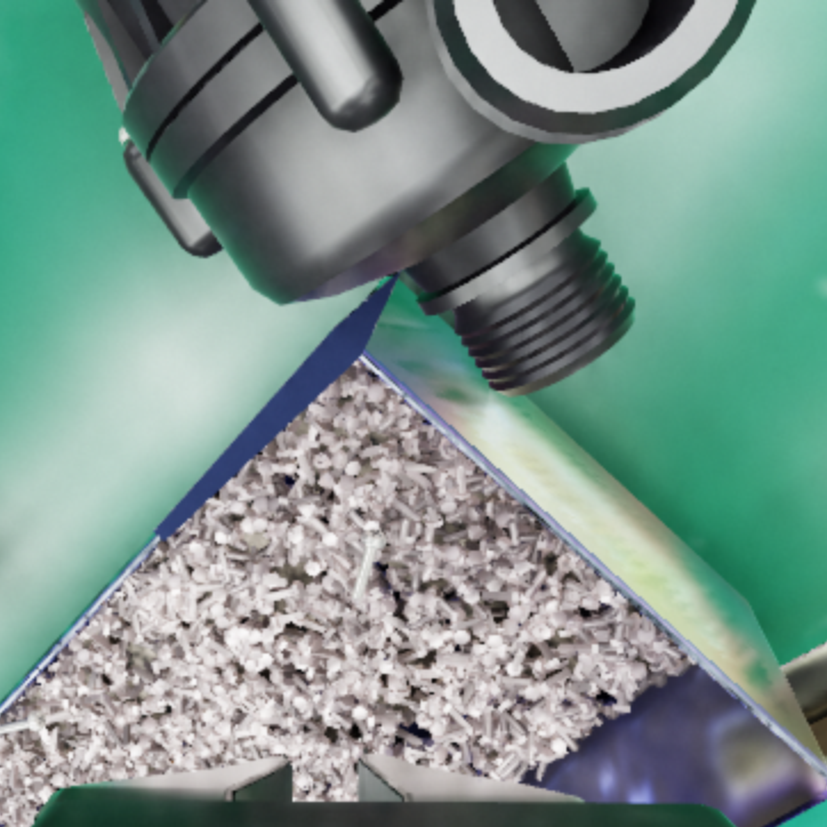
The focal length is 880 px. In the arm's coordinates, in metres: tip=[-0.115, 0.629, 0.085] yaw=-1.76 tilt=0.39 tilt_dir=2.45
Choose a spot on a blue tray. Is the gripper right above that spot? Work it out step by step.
Blue tray: pixel (734, 741)
Going straight down, the gripper lands at: (373, 610)
Error right in the picture ≈ 0.079 m
Error up in the picture ≈ -0.007 m
Picture right, in the arm's axes = (cos(yaw), sin(yaw)) = (cos(-1.76), sin(-1.76)) = (-0.188, -0.982)
Picture up, in the arm's axes = (-sin(yaw), cos(yaw)) = (0.982, -0.188)
Move = error right × picture right + error up × picture up = 0.079 × (-0.188, -0.982) + (-0.007) × (0.982, -0.188) = (-0.022, -0.076) m
Target = tip + move = (-0.115, 0.629) + (-0.022, -0.076) = (-0.137, 0.553) m
Distance to move = √((-0.022)² + (-0.076)²) = 0.079 m
Lined up (within 0.02 m)? 0.079 ≥ 0.02, so no
